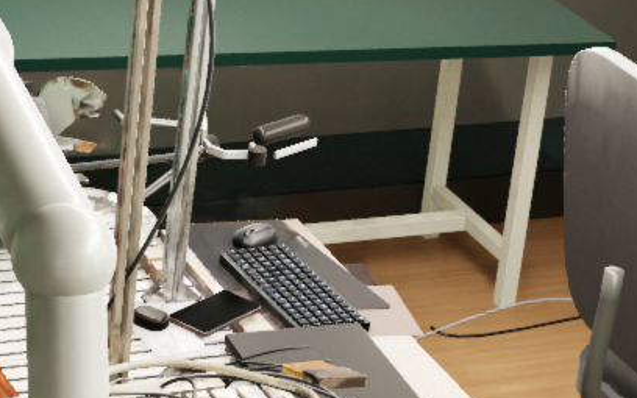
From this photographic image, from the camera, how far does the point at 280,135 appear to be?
418.9cm

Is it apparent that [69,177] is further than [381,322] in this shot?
No

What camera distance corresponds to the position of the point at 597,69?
4.072m

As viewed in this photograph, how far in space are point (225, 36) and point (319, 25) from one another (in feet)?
0.770

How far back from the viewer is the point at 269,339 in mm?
3732

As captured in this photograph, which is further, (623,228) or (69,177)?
(623,228)

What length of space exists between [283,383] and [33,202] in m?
1.176

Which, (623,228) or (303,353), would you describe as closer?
(303,353)

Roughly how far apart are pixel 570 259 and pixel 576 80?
1.192 feet

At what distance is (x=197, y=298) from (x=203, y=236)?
27.8 cm

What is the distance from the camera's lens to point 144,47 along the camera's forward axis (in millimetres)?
3225

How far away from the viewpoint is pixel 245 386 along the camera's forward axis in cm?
346.8

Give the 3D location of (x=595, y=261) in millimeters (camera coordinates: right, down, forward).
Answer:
(493, 111, 4237)

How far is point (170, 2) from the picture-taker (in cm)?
517.6

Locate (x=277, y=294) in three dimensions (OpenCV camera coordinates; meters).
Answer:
(-0.068, 0.156, 3.892)

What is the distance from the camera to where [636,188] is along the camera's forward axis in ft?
13.247

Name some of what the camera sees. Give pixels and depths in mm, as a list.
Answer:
- white paper (156, 339): 3723 mm
- keyboard (309, 297): 3895 mm
- phone (192, 320): 3776 mm

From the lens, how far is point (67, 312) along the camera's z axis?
2300 mm
